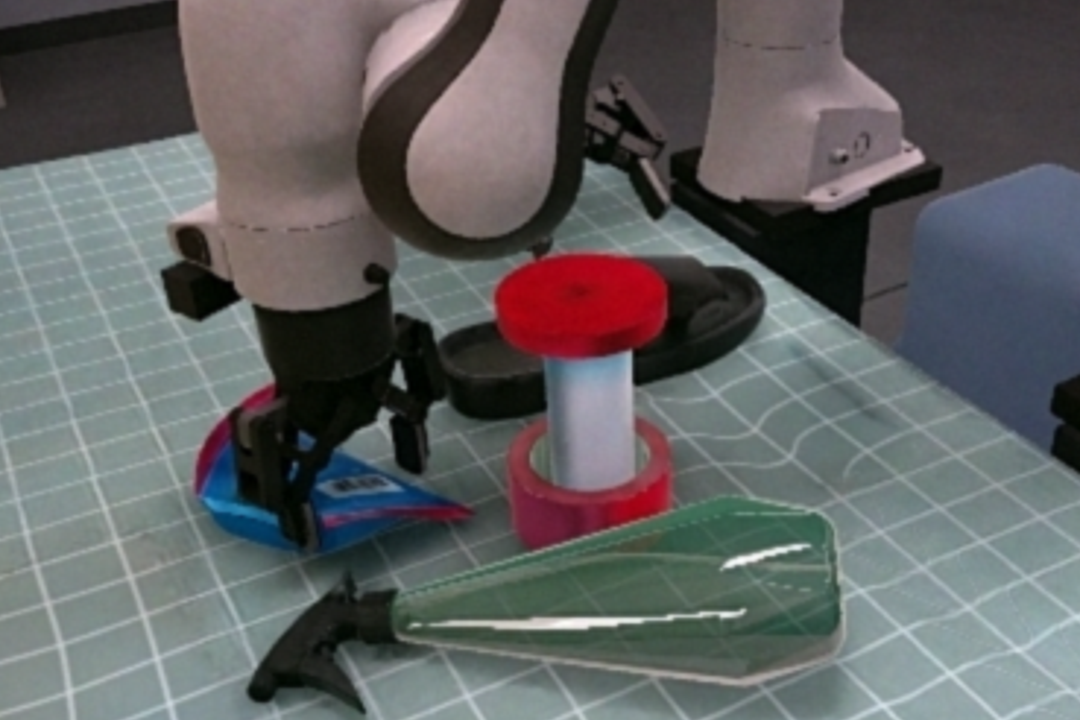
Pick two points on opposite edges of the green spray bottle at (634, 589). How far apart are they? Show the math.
Physical span: about 23.6 cm
Edge pixels: (410, 589), (842, 589)
Span in the image = 842 - 410 = 432 px
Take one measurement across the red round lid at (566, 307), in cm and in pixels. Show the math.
Physical span: about 9.5 cm
Edge pixels: (494, 307), (667, 307)
Span in the image = 667 - 494 = 173 px
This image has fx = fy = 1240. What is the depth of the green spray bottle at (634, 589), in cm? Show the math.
Distance = focal length * physical span / span in the image = 1240 * 23.6 / 432 = 67.7 cm
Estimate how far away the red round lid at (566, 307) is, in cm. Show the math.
Distance = focal length * physical span / span in the image = 1240 * 9.5 / 173 = 68.1 cm
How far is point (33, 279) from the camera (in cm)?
106.3
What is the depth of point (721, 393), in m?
0.906
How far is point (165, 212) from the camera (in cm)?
117.3
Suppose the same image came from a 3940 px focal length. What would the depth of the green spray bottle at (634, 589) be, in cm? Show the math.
Distance = focal length * physical span / span in the image = 3940 * 23.6 / 432 = 215.2 cm
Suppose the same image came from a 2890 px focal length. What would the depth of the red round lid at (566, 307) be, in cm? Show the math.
Distance = focal length * physical span / span in the image = 2890 * 9.5 / 173 = 158.7 cm
